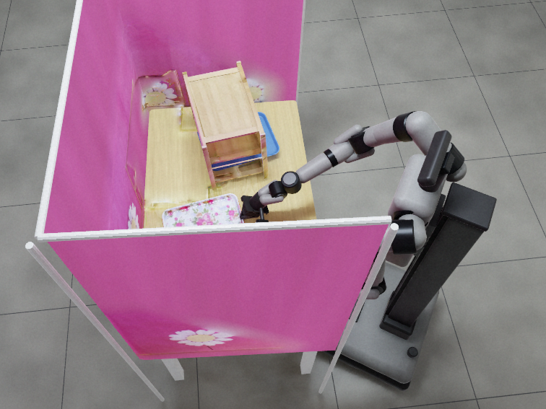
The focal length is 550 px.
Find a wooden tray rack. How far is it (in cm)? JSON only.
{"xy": [242, 125], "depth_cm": 193.3}
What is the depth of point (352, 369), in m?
2.443
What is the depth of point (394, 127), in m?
1.664
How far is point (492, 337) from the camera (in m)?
2.503
